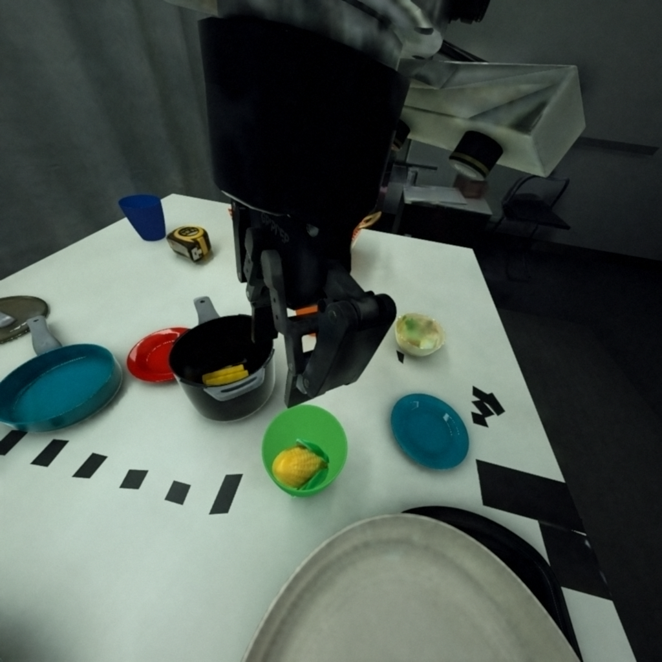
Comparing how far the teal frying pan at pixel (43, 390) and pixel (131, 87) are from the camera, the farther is pixel (131, 87).
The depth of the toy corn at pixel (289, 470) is 23.2 cm.
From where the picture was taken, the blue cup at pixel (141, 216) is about 54.3 cm away.
